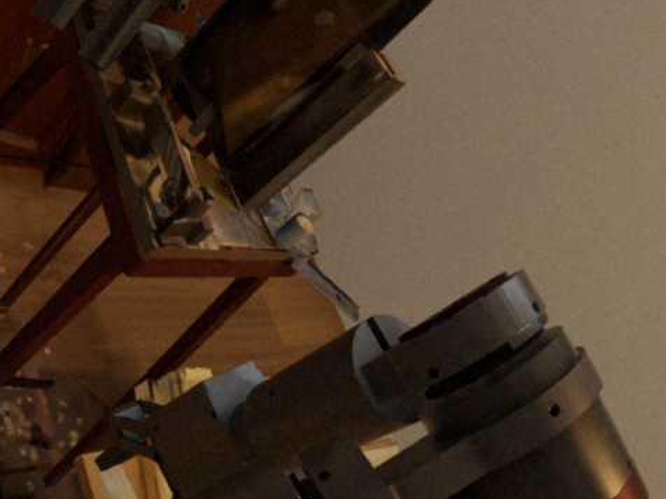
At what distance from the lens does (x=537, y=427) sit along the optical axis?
0.21m

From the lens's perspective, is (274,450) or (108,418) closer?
(274,450)

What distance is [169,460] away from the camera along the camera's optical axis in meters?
0.38

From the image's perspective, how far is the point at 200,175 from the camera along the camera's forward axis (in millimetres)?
682

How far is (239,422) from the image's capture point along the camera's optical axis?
12.81 inches

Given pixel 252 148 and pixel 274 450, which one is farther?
pixel 252 148

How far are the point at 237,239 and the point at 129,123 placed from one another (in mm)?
166

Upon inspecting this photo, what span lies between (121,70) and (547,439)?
0.62 m

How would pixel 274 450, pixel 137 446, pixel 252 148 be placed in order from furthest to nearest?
pixel 252 148 > pixel 137 446 > pixel 274 450

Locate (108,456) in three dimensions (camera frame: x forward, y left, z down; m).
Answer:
(0.457, 0.167, 0.160)

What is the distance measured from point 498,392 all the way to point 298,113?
1.635ft

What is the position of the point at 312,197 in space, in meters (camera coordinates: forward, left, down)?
(0.747, 0.023, -0.060)

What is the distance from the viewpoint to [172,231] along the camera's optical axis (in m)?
0.59

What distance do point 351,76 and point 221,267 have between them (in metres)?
0.24

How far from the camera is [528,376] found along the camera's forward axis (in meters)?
0.21

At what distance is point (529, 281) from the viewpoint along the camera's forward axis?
23.6 centimetres

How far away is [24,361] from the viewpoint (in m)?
0.70

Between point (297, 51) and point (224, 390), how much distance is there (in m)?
0.39

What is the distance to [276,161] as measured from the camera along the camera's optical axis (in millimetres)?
675

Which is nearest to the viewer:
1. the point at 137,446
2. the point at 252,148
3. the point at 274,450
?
the point at 274,450

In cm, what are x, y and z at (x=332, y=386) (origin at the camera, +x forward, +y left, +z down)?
(26.8, 0.0, 5.7)

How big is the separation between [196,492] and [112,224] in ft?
1.45
